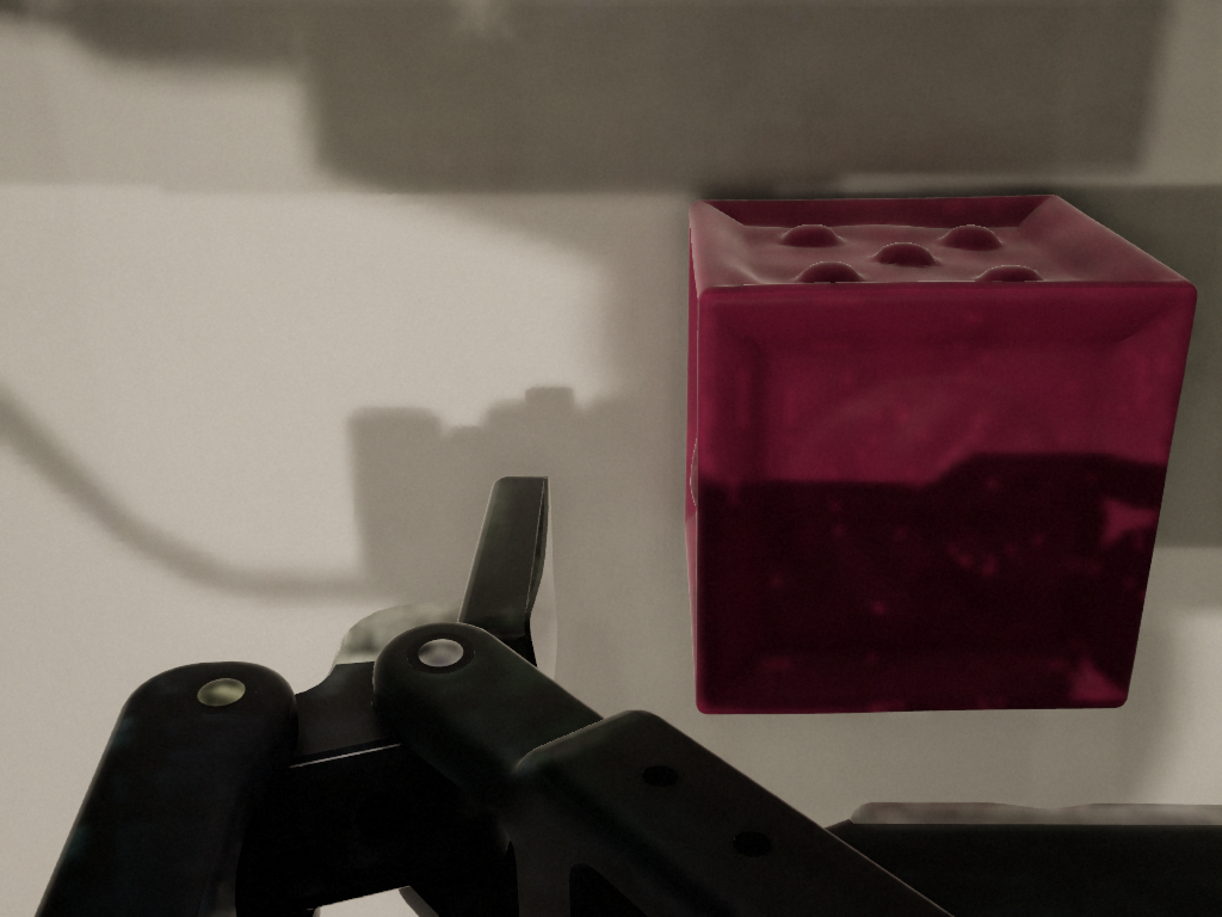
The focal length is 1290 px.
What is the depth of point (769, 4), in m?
0.18
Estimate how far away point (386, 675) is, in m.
0.11
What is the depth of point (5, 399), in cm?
20.2
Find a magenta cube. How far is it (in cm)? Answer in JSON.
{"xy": [962, 463], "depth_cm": 14.8}
